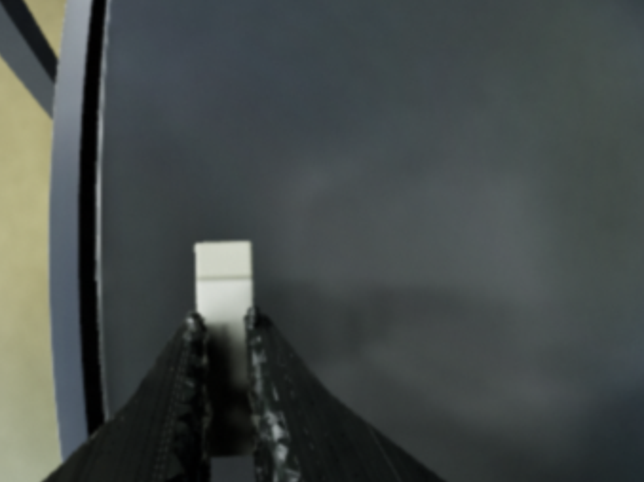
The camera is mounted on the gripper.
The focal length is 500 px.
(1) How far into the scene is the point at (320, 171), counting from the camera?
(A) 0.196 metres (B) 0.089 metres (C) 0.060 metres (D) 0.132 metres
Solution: (D)
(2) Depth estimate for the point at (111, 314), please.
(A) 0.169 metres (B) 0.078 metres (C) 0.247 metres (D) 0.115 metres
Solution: (D)
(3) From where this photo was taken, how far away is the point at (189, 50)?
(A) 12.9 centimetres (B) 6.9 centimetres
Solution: (A)
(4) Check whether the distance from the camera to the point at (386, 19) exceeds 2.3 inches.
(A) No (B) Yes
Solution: (B)
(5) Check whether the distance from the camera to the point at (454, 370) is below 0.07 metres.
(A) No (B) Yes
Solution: (A)
